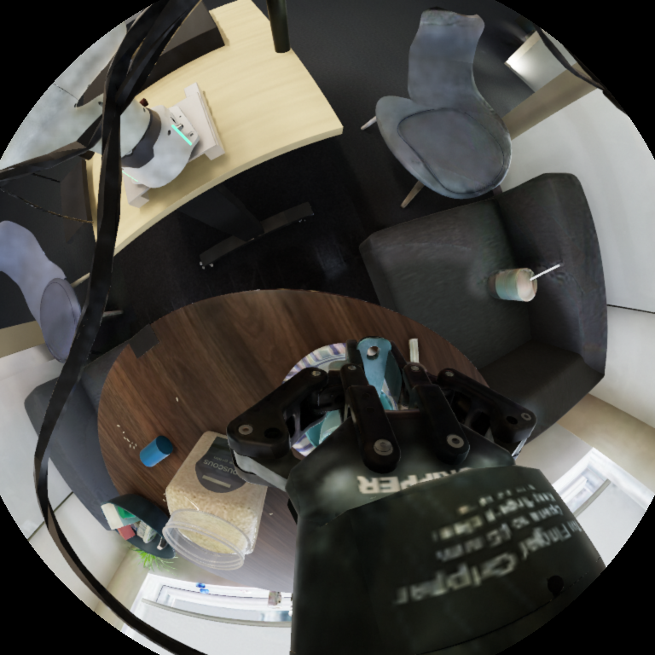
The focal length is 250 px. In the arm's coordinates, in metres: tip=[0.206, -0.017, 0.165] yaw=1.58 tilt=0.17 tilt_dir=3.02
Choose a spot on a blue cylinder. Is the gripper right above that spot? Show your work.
Blue cylinder: pixel (157, 449)
Where the gripper would land: (349, 326)
Offset right in the image ≈ -0.256 m
Offset up in the image ≈ -0.176 m
Image right, in the arm's axes = (cos(yaw), sin(yaw)) = (cos(1.58), sin(1.58)) = (-0.009, 1.000)
Image up, in the arm's axes = (-sin(yaw), cos(yaw)) = (-1.000, -0.009)
Move = offset right × image right + offset up × image up = -0.256 × (-0.009, 1.000) + (-0.176) × (-1.000, -0.009) = (0.178, -0.254) m
New position = tip + move = (0.206, -0.017) + (0.178, -0.254) = (0.384, -0.271) m
Distance to move = √(0.178² + (-0.254)²) = 0.310 m
Lined up (within 0.02 m)? 0.310 ≥ 0.02, so no
